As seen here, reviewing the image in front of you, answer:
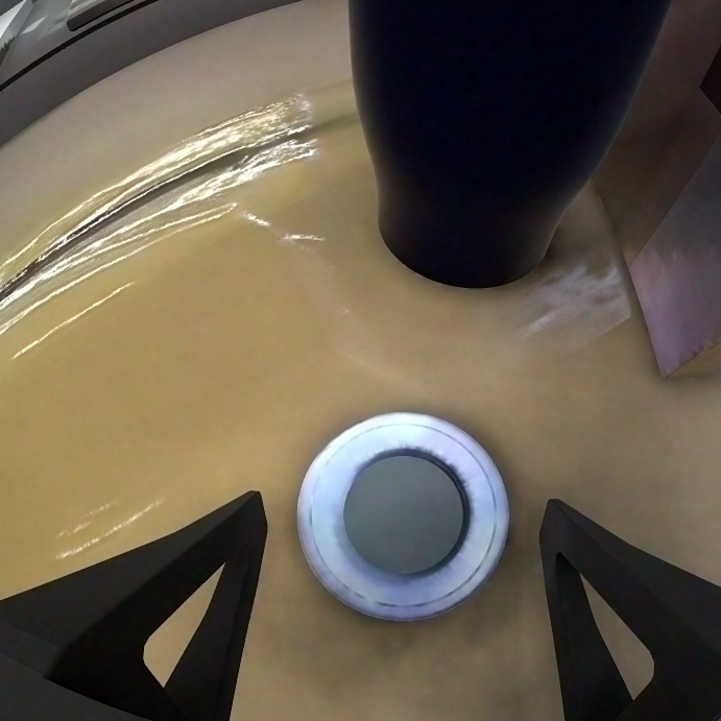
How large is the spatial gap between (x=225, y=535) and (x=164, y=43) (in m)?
0.421

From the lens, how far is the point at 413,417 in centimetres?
12.4

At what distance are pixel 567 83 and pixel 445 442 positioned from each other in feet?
0.316

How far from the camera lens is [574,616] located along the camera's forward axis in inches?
3.21

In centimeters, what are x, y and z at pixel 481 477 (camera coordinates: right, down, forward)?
(3.3, 3.2, 11.5)

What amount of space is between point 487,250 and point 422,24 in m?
0.079

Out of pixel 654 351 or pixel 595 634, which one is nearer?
pixel 595 634

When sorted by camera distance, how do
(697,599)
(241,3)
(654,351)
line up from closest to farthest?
1. (697,599)
2. (654,351)
3. (241,3)

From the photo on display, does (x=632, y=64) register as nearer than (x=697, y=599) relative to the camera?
No

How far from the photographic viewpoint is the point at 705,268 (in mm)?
106

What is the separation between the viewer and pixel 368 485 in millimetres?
118

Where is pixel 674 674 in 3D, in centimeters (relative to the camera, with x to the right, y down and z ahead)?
(4.4, 4.5, 3.9)

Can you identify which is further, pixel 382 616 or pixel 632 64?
pixel 382 616

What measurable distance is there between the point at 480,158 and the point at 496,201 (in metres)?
0.017

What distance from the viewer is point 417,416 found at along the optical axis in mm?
125

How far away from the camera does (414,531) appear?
0.367ft

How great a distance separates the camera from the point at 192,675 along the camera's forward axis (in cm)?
7.7

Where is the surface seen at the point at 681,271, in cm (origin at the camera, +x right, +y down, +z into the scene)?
(10.7, -3.3, 11.9)

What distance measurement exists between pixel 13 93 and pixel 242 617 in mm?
584

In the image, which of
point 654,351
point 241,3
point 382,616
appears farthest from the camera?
point 241,3

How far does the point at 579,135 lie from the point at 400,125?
0.044m

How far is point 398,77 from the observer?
0.087 metres

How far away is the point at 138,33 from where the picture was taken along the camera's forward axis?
1.083ft
